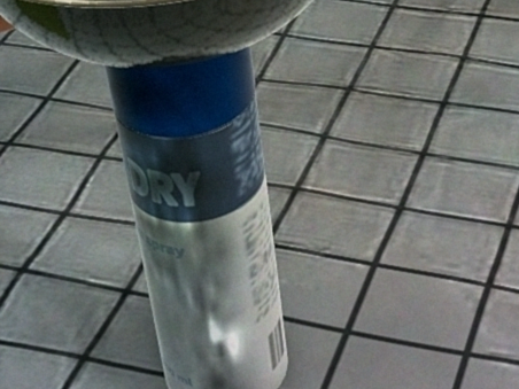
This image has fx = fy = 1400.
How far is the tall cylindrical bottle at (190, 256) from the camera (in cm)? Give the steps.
Actual size: about 4.5 cm
Endpoints: (143, 264), (273, 243)
Apparent size = sqrt((273 - 143)^2 + (264 - 243)^2) = 132 px
Depth = focal length * actual size / apparent size = 1400 * 4.5 / 132 = 47.7 cm
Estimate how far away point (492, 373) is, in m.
0.520
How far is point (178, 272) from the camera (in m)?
0.471
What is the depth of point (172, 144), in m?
0.438
